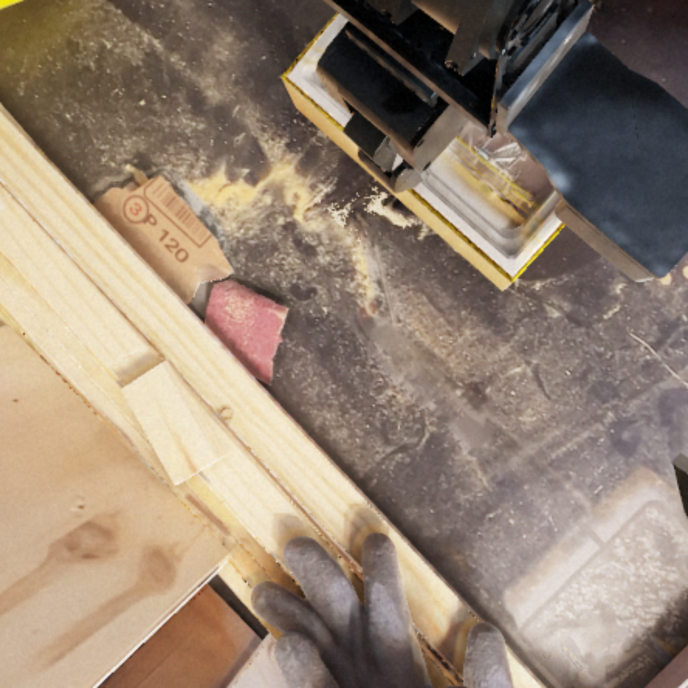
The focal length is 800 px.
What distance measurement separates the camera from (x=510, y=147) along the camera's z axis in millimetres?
433

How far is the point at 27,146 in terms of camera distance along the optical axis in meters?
0.50

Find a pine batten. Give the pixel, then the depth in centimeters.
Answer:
(84, 299), 48.4 centimeters

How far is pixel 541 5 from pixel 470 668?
0.35 metres

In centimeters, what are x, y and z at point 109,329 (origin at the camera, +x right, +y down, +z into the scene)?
(-14.0, -0.9, 48.1)

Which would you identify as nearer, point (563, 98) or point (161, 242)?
point (563, 98)

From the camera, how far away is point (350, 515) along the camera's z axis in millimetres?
467

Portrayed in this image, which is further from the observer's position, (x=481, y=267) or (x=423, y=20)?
(x=481, y=267)

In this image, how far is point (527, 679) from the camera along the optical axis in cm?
45.2

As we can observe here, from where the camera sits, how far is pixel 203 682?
0.44m

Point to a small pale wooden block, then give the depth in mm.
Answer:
(169, 433), 464 mm

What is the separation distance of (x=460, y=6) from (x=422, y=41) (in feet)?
0.28

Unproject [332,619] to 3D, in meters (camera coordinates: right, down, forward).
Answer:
(-0.006, 0.147, 0.437)

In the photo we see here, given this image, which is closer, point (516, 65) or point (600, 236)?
point (516, 65)

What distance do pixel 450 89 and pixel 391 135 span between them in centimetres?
4.4

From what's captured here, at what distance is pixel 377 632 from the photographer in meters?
0.43

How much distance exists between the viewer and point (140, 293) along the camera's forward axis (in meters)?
0.49

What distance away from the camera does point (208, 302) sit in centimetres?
50.2

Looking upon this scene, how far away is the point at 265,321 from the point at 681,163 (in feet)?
0.96
